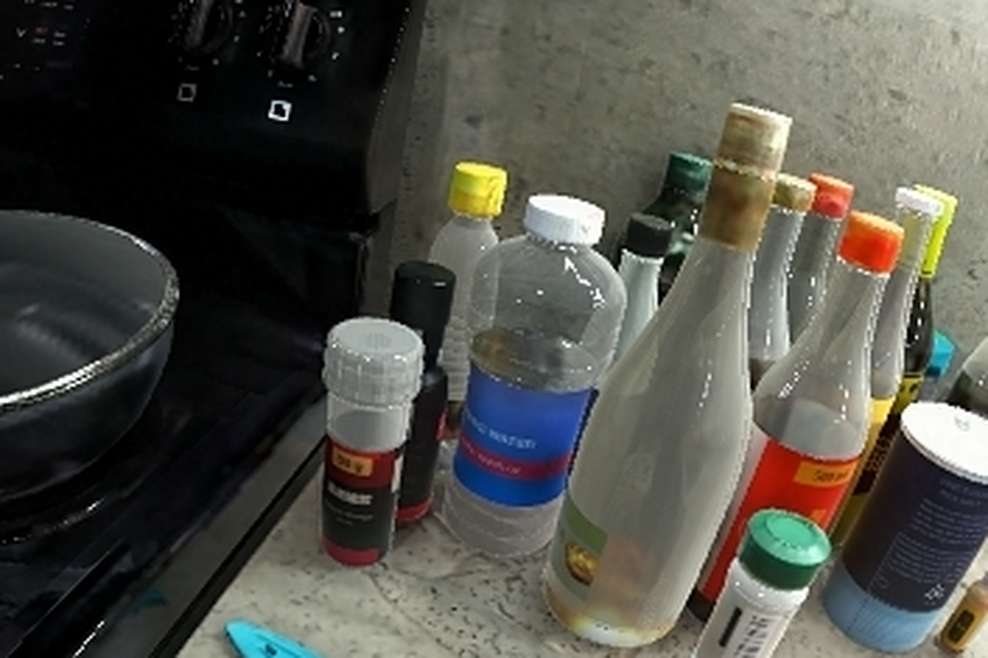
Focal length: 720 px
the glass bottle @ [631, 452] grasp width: 7.4 centimetres.
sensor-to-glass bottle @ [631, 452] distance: 32.1 centimetres.
